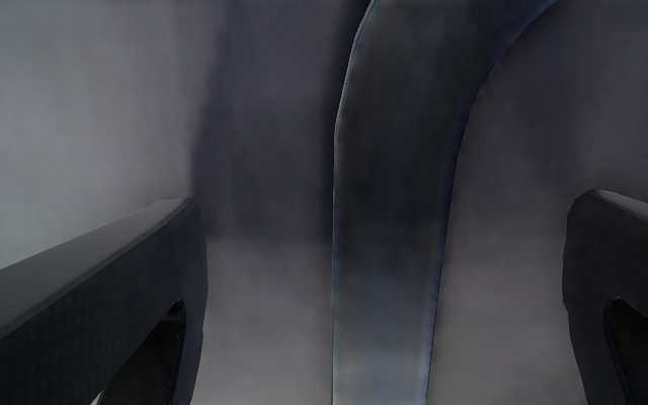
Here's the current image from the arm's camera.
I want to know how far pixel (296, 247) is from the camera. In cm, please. 9.0
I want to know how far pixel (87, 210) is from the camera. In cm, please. 8.6
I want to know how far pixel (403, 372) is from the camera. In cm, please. 9.9
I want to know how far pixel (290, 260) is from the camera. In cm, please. 9.2
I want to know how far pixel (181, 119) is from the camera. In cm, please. 7.9
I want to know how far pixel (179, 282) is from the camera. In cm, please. 6.7
